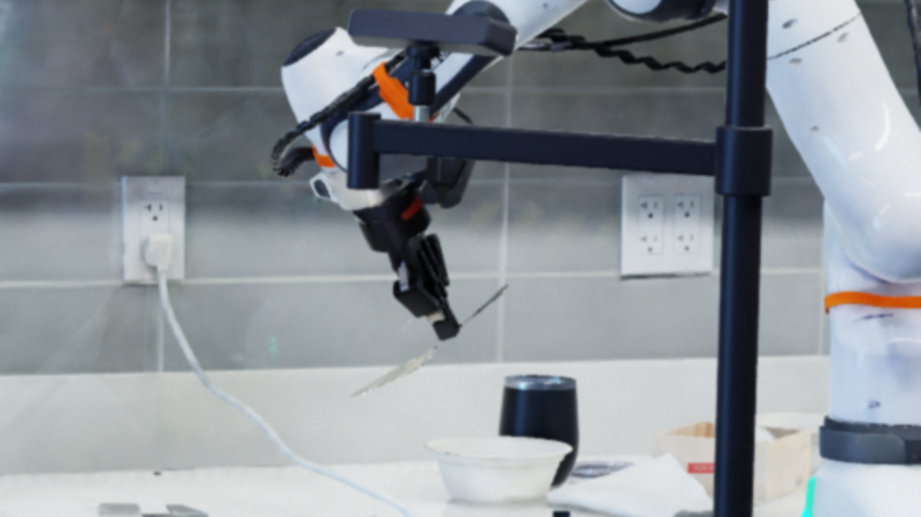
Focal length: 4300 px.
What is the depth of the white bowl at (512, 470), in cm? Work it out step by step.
Physical span ≈ 12.3 cm
Edges: (438, 468), (556, 472)
Span in the image = √((556 - 438)² + (472 - 468)²) = 118 px
Distance = focal length × physical span / span in the image = 4300 × 12.3 / 118 = 448.2 cm
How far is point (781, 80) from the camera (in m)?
4.07
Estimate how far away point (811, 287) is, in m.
4.97
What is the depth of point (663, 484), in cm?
449.3
